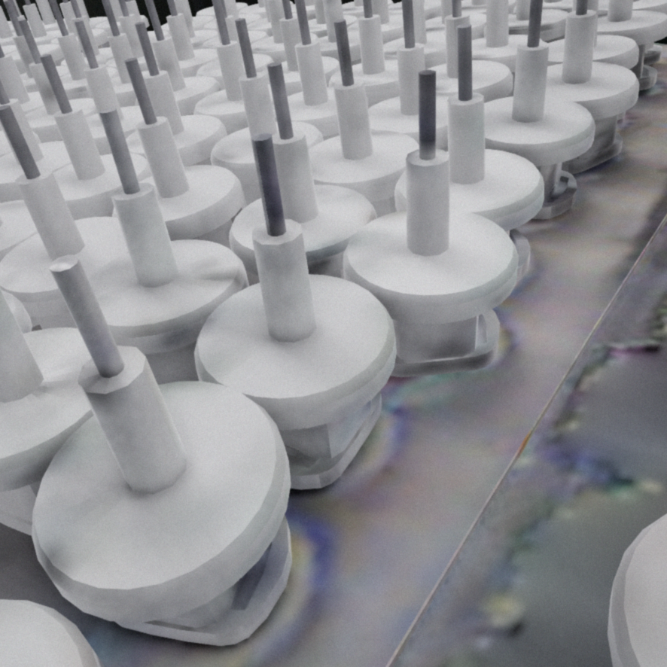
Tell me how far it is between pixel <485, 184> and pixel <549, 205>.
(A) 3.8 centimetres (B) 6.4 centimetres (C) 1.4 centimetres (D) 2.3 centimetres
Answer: (A) 3.8 centimetres
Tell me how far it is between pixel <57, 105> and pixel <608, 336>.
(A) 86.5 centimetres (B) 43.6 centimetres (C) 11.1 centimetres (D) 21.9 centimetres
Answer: (D) 21.9 centimetres
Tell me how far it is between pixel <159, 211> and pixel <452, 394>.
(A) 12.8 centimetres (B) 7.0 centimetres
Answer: (B) 7.0 centimetres
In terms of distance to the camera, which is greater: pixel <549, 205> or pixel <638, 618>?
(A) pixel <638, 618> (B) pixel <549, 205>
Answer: (B) pixel <549, 205>
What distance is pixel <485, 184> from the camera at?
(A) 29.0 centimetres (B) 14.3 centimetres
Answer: (B) 14.3 centimetres
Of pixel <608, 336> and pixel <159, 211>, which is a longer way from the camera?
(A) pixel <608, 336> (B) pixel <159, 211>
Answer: (A) pixel <608, 336>
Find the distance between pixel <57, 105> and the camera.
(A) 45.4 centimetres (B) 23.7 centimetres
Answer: (B) 23.7 centimetres
